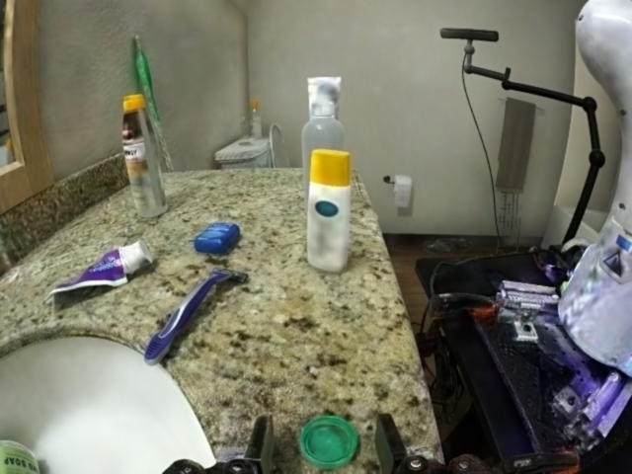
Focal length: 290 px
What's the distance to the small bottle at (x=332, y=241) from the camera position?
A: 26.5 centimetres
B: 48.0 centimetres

A

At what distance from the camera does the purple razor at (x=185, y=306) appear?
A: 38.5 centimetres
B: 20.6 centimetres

B

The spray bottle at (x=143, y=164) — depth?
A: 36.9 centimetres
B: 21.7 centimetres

A

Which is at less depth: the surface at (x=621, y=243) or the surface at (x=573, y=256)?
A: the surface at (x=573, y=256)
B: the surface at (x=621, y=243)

B

